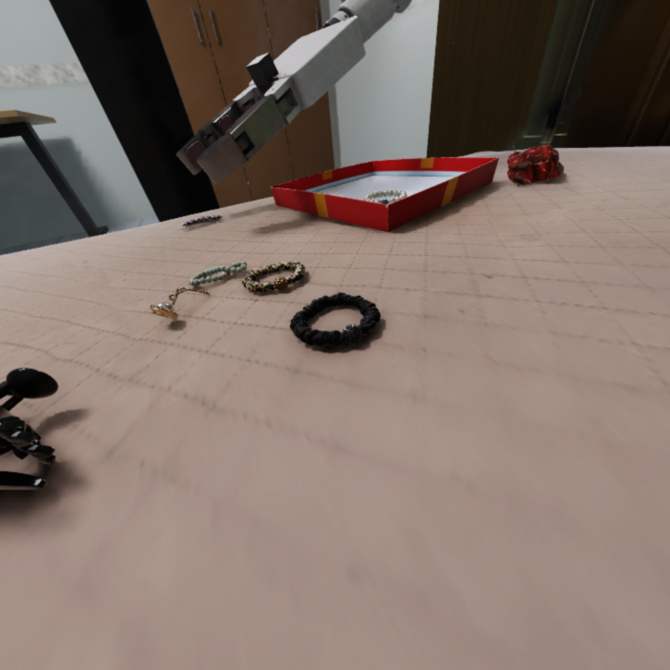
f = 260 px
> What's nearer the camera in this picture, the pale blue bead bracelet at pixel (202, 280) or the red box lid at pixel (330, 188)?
pale blue bead bracelet
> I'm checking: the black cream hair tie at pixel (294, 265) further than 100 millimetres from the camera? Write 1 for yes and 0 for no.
1
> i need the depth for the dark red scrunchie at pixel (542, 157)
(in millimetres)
374
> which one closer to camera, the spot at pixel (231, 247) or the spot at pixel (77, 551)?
spot at pixel (77, 551)
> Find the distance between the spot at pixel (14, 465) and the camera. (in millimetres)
123
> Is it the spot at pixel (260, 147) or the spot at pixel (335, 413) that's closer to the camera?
spot at pixel (335, 413)
